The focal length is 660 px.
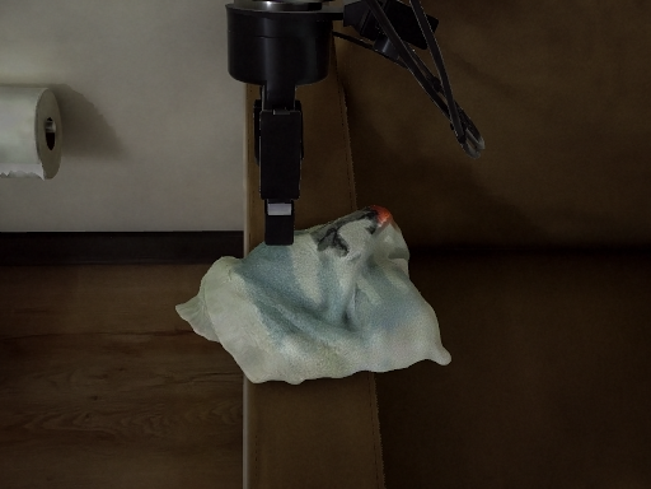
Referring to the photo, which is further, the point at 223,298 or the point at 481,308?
the point at 481,308

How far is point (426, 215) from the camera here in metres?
0.831

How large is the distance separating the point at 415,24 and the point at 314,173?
22.5cm

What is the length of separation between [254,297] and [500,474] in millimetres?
402

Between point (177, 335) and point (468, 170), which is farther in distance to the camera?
point (177, 335)

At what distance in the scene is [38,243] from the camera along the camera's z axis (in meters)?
1.248

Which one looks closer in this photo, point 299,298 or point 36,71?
point 299,298

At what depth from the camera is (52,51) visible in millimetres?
854

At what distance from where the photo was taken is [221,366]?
1.257 meters

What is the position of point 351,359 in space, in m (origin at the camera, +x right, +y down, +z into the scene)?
(0.020, 0.088, 0.504)

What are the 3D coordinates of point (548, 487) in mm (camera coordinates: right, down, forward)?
(249, 270, 738)

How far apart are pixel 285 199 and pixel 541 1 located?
0.356m

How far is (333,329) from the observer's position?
1.662ft

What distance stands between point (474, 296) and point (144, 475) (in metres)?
0.674

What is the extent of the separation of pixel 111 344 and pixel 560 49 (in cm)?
95.5

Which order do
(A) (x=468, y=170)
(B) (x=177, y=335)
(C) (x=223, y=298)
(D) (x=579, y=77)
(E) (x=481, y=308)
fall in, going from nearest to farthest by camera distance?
(C) (x=223, y=298) → (D) (x=579, y=77) → (A) (x=468, y=170) → (E) (x=481, y=308) → (B) (x=177, y=335)

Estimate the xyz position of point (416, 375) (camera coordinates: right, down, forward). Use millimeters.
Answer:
(109, 157, 796)

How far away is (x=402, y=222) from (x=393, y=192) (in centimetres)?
6.4

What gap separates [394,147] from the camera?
73.4 cm

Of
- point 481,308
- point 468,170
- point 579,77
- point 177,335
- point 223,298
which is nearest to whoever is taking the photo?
point 223,298

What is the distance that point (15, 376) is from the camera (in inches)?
47.72

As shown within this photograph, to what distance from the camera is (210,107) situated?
965 mm

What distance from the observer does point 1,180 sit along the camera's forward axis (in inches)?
42.85
